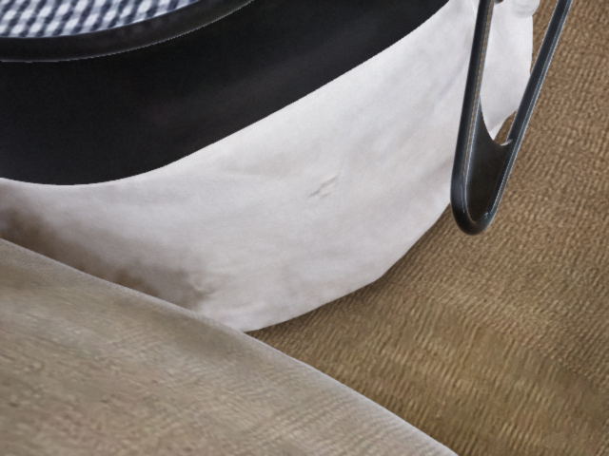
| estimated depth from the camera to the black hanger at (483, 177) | 636 mm |
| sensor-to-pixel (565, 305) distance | 908 mm |
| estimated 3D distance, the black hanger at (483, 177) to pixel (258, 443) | 148 mm |
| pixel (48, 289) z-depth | 686 mm |
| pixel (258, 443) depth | 592 mm |
